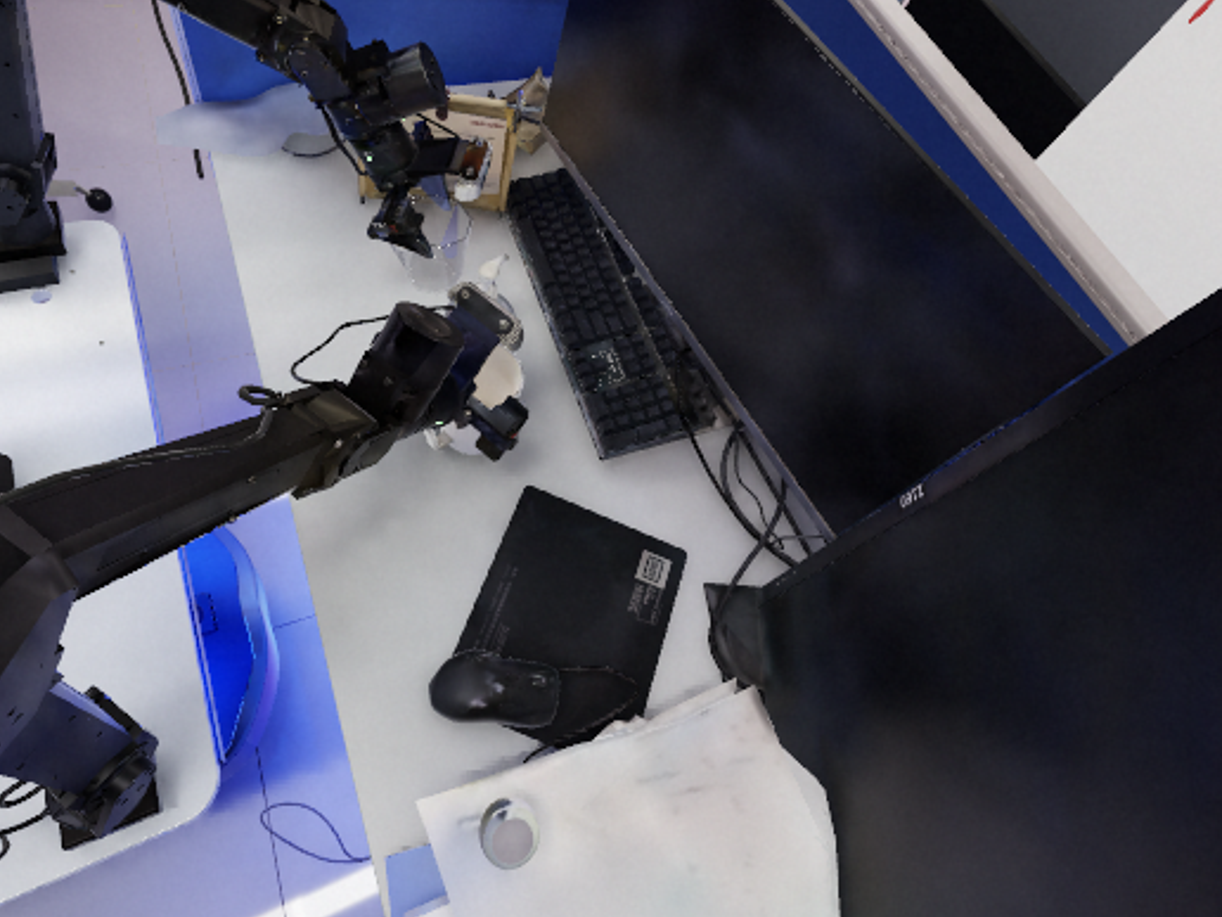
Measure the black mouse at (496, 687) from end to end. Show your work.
Actual size ≈ 12.5 cm
Edges: (428, 682), (558, 692)
Size in the image = √((558 - 428)² + (692 - 682)²) = 130 px
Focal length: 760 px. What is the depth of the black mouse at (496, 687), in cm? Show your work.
Distance = focal length · actual size / size in the image = 760 · 12.5 / 130 = 73.1 cm
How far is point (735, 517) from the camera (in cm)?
91.4
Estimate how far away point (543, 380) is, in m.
0.951
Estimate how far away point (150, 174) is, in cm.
185.7
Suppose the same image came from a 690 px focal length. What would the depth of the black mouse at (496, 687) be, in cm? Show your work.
Distance = focal length · actual size / size in the image = 690 · 12.5 / 130 = 66.3 cm
